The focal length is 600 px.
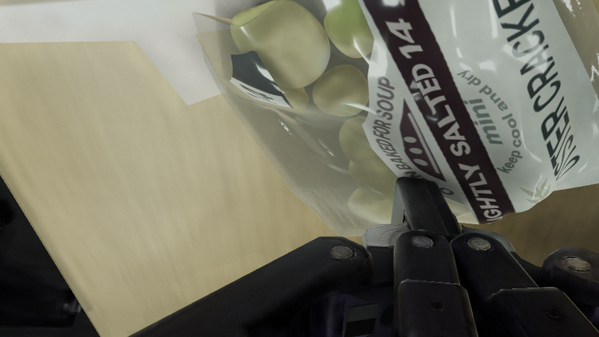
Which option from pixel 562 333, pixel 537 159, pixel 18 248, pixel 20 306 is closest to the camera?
pixel 562 333

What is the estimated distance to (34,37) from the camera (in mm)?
156

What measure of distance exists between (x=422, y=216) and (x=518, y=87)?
1.49 inches

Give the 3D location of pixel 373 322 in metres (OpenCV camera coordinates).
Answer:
(0.015, 0.032, 0.123)

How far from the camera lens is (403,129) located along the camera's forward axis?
147mm

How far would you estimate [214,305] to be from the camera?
103mm

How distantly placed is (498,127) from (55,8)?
0.114 m

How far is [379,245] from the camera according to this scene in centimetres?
13.5

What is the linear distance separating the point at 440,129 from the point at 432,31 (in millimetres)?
27

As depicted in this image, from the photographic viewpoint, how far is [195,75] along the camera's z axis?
163mm

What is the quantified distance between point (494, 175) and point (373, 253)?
1.82 inches

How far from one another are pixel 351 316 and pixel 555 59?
7.8 cm

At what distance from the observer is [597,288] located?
0.114 metres

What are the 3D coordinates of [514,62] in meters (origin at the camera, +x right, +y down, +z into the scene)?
(0.050, -0.025, 0.140)

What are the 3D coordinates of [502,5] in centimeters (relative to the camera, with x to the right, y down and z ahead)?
(4.5, -3.6, 13.3)

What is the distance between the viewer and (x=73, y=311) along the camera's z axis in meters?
1.689

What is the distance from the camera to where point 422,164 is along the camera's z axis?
15.8 cm

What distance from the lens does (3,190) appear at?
4.561 feet

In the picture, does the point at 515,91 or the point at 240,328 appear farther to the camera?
the point at 515,91

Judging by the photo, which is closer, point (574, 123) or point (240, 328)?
point (240, 328)

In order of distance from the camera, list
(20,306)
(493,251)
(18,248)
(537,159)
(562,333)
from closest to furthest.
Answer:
1. (562,333)
2. (493,251)
3. (537,159)
4. (18,248)
5. (20,306)

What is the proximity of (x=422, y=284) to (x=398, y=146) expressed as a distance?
56mm

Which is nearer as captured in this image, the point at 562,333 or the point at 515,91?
the point at 562,333
